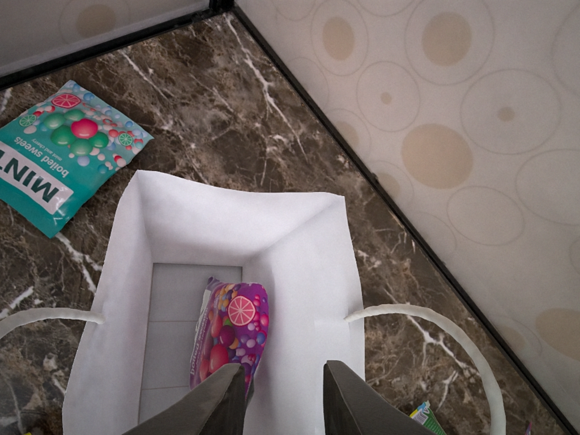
The difference in camera distance, the point at (350, 211) minus the point at (470, 25), is 16 centimeters.
The difference in camera distance, the point at (150, 43) minus the point at (542, 132), is 11 centimeters.
The difference in camera distance, the point at (323, 166) minus the point at (53, 222), is 16 centimeters.
In this image, the depth of the point at (344, 305) is roughly 19 centimeters.
The distance separating the point at (150, 43) and the point at (323, 166) is roughly 31 centimeters.
